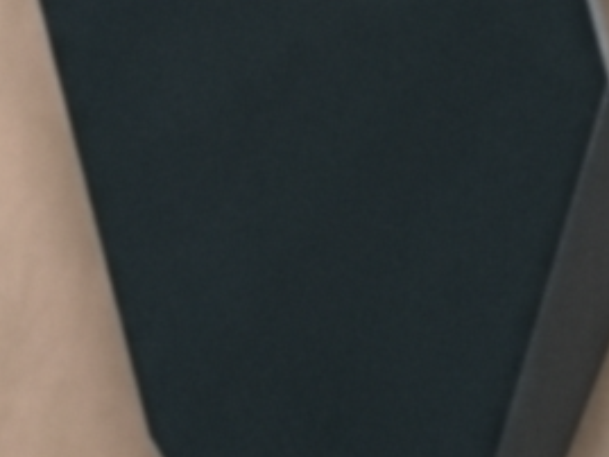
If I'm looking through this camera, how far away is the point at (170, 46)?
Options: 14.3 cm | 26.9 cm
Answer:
26.9 cm
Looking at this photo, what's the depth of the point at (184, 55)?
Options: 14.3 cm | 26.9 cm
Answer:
26.9 cm
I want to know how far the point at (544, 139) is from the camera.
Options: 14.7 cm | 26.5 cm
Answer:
26.5 cm
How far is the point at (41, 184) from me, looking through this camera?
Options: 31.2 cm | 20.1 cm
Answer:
31.2 cm
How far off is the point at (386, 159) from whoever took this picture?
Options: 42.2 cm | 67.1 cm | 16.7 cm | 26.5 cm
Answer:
26.5 cm
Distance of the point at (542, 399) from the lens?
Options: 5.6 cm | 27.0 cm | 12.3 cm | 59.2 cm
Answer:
27.0 cm
